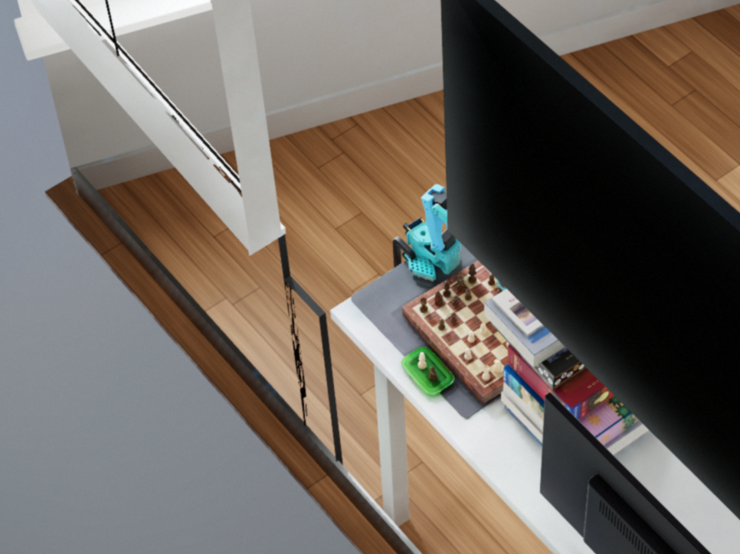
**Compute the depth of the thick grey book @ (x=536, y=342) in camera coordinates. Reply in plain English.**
Roughly 3.98 meters from the viewpoint.

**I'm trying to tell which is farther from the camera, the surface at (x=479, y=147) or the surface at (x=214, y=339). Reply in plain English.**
The surface at (x=214, y=339), it's more distant.

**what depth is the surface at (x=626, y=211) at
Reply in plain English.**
Roughly 3.04 meters from the viewpoint.

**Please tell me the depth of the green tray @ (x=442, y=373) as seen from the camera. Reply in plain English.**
Its depth is about 4.33 meters.

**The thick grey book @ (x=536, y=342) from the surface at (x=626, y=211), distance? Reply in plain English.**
~0.97 meters

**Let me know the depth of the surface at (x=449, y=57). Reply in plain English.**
Looks like 3.25 meters.

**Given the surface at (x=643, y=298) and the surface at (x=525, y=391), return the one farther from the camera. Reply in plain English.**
Looks like the surface at (x=525, y=391).

